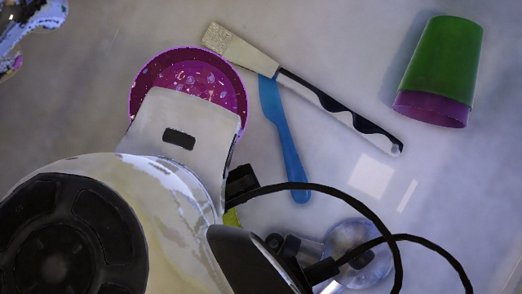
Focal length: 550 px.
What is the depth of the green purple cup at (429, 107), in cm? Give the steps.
True size ≈ 7.3 cm
Endpoints: (395, 99), (468, 117)
Apparent size = √((468 − 395)² + (117 − 99)²) = 75 px
Distance from the camera = focal length × true size ÷ apparent size = 550 × 7.3 ÷ 75 = 53.5 cm
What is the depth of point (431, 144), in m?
0.613
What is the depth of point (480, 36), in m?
0.551
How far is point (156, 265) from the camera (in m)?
0.201
